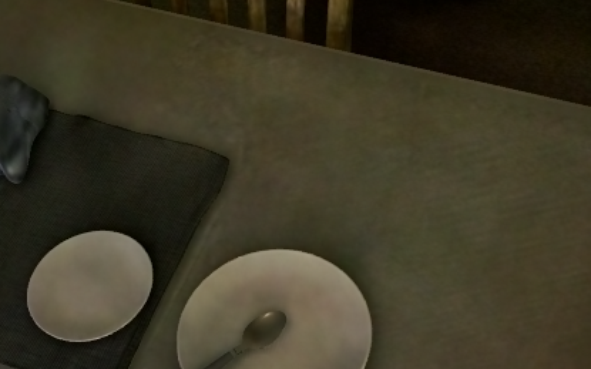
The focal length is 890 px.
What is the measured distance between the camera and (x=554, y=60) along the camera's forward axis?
2.15 metres

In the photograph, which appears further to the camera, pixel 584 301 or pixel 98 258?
pixel 98 258

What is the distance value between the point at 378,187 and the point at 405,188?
30 millimetres

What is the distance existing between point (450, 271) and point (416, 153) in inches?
6.46

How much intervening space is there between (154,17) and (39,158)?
0.28 meters

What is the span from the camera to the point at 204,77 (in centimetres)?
116.0

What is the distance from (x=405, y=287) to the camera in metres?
0.94

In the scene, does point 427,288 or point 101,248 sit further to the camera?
point 101,248

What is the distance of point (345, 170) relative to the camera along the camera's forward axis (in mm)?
1043

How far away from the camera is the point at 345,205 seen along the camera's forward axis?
1.01m

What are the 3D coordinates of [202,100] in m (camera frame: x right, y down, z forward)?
(-0.118, -0.107, 1.135)

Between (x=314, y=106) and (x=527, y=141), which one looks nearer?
(x=527, y=141)

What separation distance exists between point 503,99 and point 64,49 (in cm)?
59.0

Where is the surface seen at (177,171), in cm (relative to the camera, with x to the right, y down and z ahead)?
(-14.1, -1.5, 106.2)

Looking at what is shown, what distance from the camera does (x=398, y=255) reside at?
0.96 meters

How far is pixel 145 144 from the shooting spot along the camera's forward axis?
1093mm

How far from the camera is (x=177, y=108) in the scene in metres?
1.13
